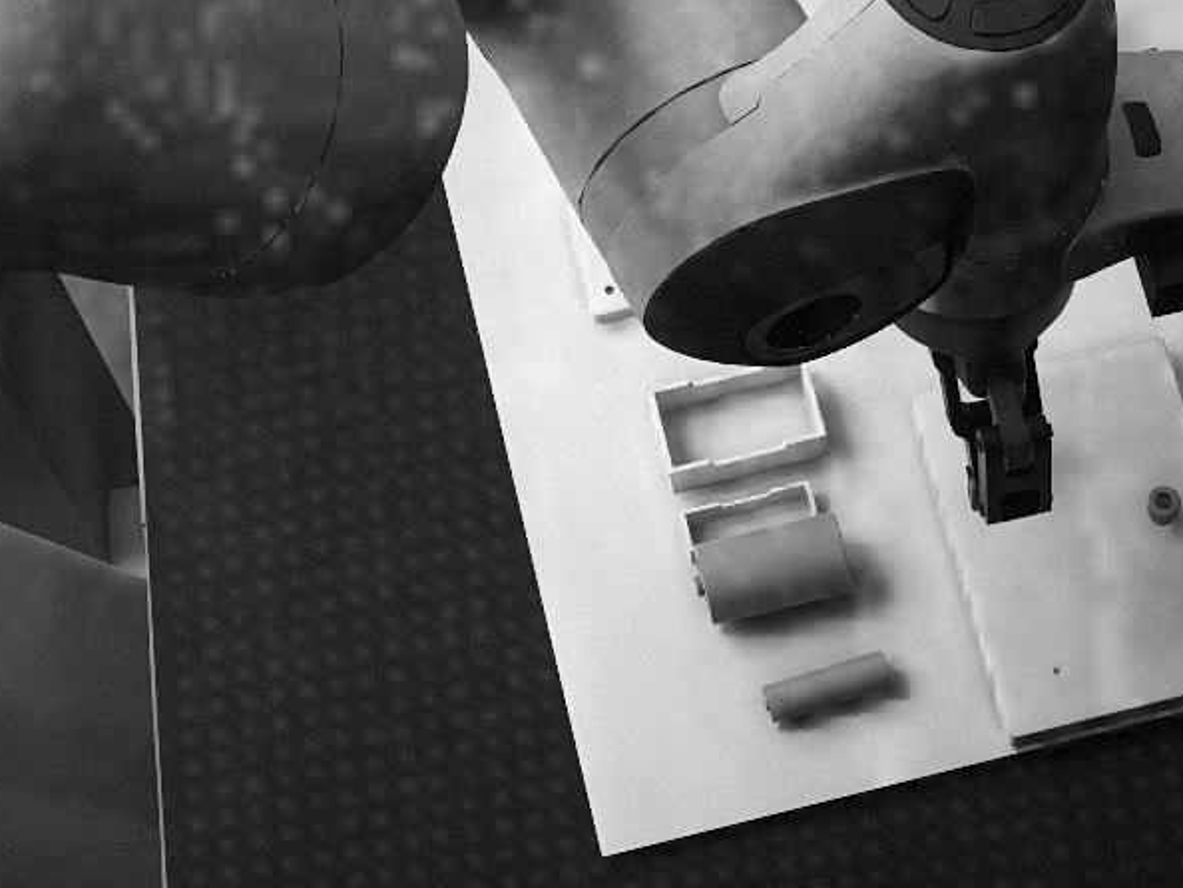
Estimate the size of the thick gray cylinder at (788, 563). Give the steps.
Physical size ≈ 6.1 cm
Edge pixels: (696, 587), (844, 550)
Apparent size = sqrt((844 - 696)^2 + (587 - 550)^2) = 153 px
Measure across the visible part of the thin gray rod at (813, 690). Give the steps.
Physical size ≈ 5.1 cm
Edge pixels: (765, 705), (888, 667)
Apparent size = sqrt((888 - 765)^2 + (705 - 667)^2) = 129 px
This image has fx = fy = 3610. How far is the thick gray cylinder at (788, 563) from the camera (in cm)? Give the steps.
Distance = focal length * physical size / apparent size = 3610 * 6.1 / 153 = 143.9 cm
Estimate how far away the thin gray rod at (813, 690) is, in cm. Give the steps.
Distance = focal length * physical size / apparent size = 3610 * 5.1 / 129 = 142.7 cm
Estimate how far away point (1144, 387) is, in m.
1.466
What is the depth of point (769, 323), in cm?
111.8
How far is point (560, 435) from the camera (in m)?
1.492
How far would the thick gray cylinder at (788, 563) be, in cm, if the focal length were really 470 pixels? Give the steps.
Distance = focal length * physical size / apparent size = 470 * 6.1 / 153 = 18.7 cm
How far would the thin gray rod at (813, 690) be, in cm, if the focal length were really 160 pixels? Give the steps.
Distance = focal length * physical size / apparent size = 160 * 5.1 / 129 = 6.3 cm
